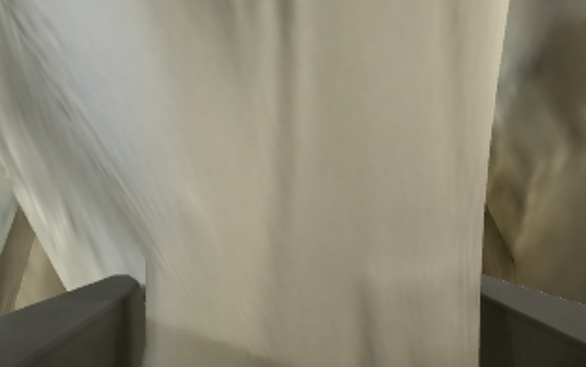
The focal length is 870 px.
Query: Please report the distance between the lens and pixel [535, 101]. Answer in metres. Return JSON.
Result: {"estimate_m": 0.238}
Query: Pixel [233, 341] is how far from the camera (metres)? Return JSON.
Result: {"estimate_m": 0.086}
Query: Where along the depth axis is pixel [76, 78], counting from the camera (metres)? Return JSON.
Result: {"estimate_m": 0.096}
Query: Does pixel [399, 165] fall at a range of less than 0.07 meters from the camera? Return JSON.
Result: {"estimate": false}
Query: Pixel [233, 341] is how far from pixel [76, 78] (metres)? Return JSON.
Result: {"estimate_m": 0.034}
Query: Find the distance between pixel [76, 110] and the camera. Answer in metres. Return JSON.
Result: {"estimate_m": 0.095}
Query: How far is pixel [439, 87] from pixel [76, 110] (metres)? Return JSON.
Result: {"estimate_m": 0.040}
